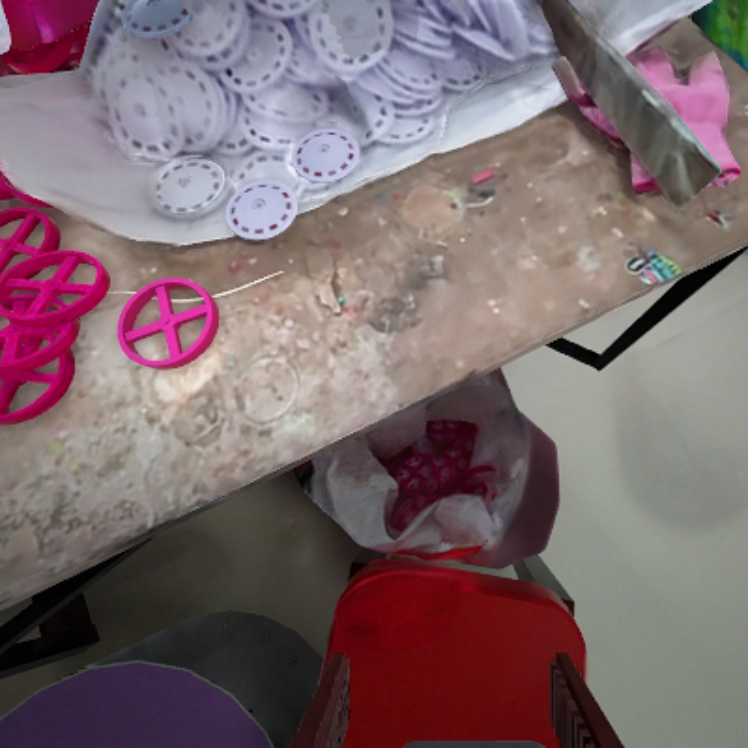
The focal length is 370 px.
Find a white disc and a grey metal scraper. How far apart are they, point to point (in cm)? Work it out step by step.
White disc: at (244, 212), depth ≈ 26.9 cm
Grey metal scraper: at (634, 98), depth ≈ 25.7 cm
Difference in the image plane ≈ 28.5 cm
Depth difference = 26.9 − 25.7 = 1.2 cm
Distance = √(difference in the image plane² + depth difference²) = √(28.5² + 1.2²) = 28.5 cm
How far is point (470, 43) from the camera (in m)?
0.297
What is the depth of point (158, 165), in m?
0.295
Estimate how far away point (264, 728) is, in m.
0.516
